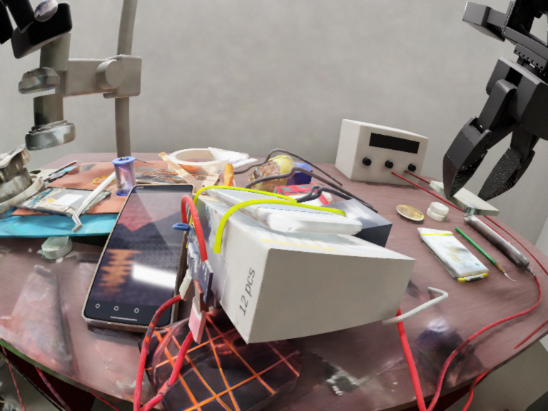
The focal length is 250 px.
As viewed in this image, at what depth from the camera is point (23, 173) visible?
22.8cm

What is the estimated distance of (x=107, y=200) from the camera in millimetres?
254

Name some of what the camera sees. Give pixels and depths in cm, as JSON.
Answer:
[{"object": "copper strip", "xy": [185, 175], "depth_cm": 30.2}, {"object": "pale grey slab", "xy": [472, 206], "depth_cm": 20.5}, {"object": "white carton", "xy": [341, 273], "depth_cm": 10.7}, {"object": "bench power supply", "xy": [394, 152], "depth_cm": 51.7}, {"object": "microscope", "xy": [54, 58], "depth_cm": 18.9}]

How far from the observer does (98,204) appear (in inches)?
9.43

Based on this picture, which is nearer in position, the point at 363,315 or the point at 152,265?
the point at 363,315

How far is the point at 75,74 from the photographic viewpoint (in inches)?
9.15

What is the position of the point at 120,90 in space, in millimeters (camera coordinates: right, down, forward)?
(-252, -189, 322)

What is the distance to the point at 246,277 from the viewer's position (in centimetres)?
9.7

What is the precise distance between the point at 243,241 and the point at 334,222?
5.3cm

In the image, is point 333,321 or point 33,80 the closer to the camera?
point 333,321

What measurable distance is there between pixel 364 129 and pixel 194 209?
0.464 metres

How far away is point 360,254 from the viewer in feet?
0.383

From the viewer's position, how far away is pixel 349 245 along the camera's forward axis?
0.457 feet

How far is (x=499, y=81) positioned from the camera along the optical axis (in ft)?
0.434

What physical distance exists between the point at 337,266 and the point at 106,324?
0.164m

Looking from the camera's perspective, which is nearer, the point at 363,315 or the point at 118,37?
the point at 363,315

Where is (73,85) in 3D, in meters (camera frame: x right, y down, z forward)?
(-0.279, -0.167, 0.237)
